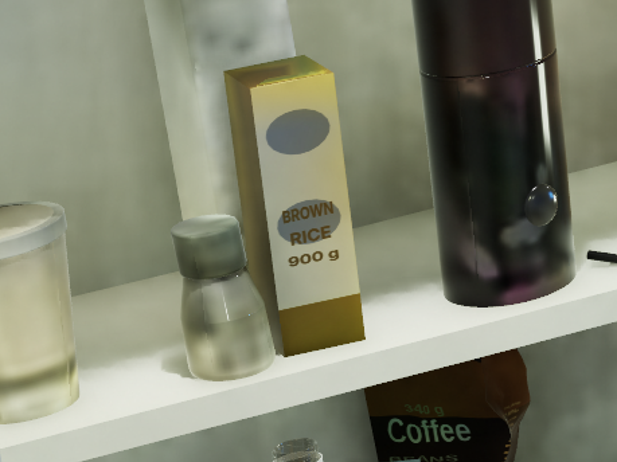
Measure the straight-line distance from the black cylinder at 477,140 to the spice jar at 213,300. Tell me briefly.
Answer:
Close to 0.17 m.
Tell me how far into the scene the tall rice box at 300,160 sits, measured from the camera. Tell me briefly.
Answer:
Around 1.69 m.
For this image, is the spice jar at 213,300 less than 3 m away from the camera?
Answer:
yep
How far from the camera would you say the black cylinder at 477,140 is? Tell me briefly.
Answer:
Close to 1.72 m.
